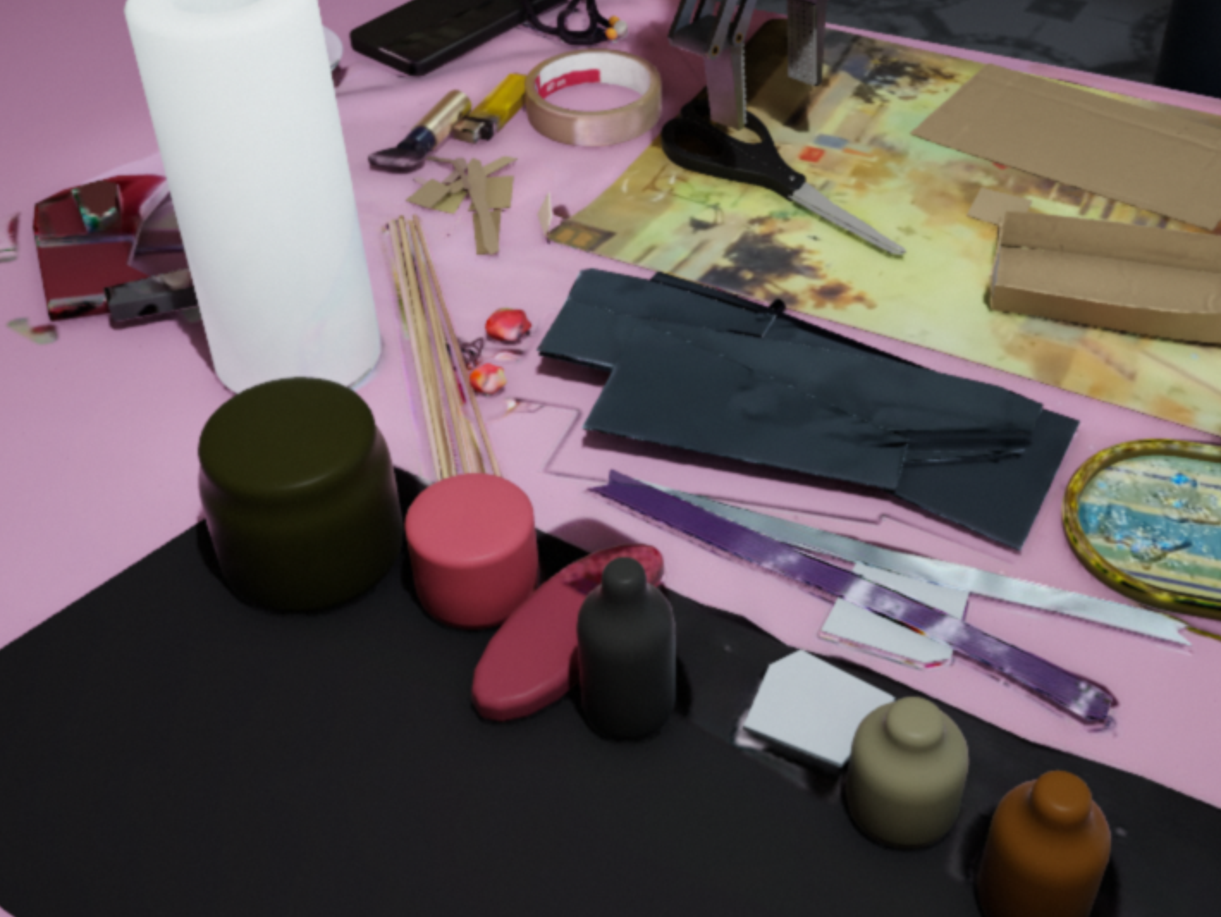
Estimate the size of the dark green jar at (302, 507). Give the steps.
Real size ≈ 10.9 cm
Edges: (271, 380), (328, 608)
Apparent size = √((328 - 271)² + (608 - 380)²) = 235 px
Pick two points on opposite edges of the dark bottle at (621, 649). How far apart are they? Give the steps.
Real size ≈ 4.0 cm
Edges: (577, 649), (675, 649)
Apparent size = 675 - 577 = 98 px
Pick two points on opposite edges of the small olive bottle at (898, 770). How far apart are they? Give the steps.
Real size ≈ 4.5 cm
Edges: (849, 765), (966, 779)
Apparent size = √((966 - 849)² + (779 - 765)²) = 118 px
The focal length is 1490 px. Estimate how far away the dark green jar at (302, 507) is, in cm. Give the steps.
Depth = focal length × real size / apparent size = 1490 × 10.9 / 235 = 69.1 cm
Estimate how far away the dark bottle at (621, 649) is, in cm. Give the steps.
Depth = focal length × real size / apparent size = 1490 × 4.0 / 98 = 60.8 cm
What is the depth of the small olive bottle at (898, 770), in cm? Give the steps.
Depth = focal length × real size / apparent size = 1490 × 4.5 / 118 = 56.8 cm
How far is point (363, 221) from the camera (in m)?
0.94
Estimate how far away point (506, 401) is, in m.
0.81
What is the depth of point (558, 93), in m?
1.05
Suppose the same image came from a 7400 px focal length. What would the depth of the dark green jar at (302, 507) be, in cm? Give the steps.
Depth = focal length × real size / apparent size = 7400 × 10.9 / 235 = 343.2 cm
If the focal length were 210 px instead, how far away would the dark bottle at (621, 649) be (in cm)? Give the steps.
Depth = focal length × real size / apparent size = 210 × 4.0 / 98 = 8.6 cm
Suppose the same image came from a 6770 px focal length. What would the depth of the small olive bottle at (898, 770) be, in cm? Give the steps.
Depth = focal length × real size / apparent size = 6770 × 4.5 / 118 = 258.2 cm
